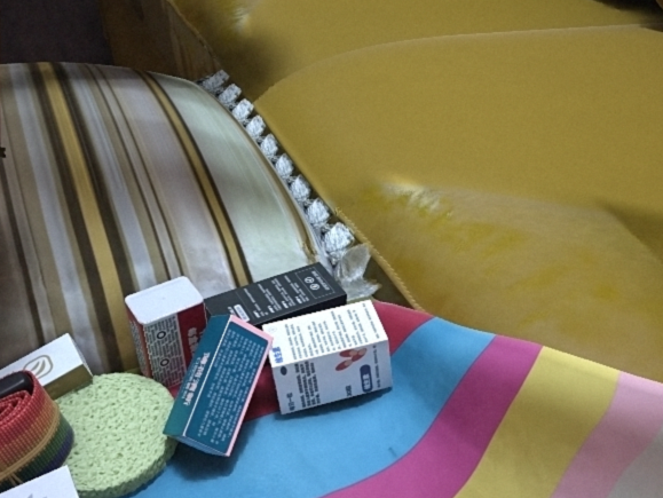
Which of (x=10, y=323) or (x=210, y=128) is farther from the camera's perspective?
(x=210, y=128)

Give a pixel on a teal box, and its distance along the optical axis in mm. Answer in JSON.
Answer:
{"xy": [238, 357], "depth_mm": 394}

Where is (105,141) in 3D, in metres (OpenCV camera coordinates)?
(-0.163, -0.078, 0.523)

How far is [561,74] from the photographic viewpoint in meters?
0.704

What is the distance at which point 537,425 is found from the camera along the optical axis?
1.075 ft

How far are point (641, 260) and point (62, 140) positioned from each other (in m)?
0.409

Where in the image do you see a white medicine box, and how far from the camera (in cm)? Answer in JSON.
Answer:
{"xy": [338, 350], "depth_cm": 40.2}

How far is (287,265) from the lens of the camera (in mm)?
514

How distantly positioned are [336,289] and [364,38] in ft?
1.507

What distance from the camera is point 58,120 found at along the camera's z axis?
20.86 inches

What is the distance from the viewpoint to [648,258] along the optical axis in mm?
483

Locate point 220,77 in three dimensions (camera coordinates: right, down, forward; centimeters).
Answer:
(-12.2, -18.9, 79.2)

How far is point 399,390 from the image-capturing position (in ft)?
1.383

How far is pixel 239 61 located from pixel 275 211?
0.326 m

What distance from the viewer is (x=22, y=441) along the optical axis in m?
0.352

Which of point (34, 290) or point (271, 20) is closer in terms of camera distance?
point (34, 290)

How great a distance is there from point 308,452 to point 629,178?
334 mm

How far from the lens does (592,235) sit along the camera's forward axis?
501 millimetres
